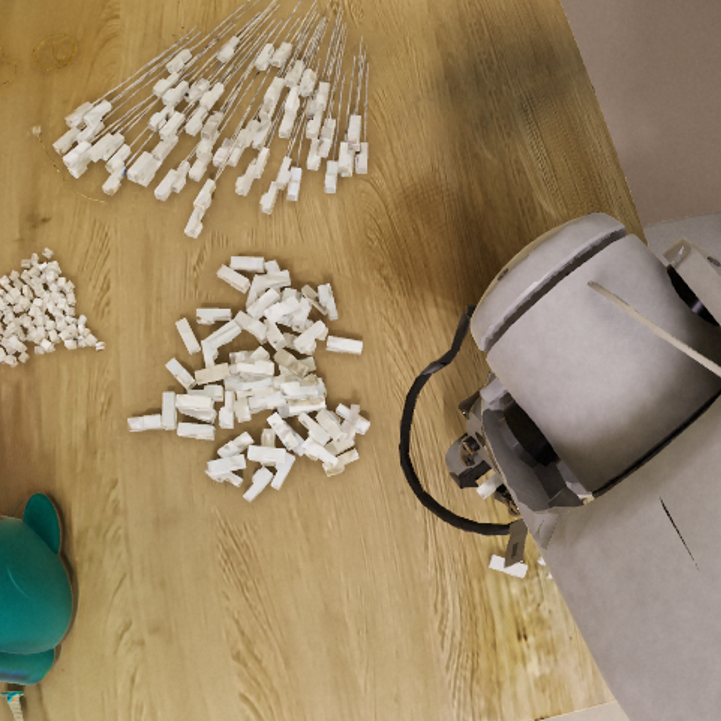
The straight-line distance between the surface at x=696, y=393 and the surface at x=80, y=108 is 22.5 inches.
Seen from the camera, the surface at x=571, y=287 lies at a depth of 9.9 inches.
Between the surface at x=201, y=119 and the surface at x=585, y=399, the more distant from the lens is the surface at x=201, y=119.
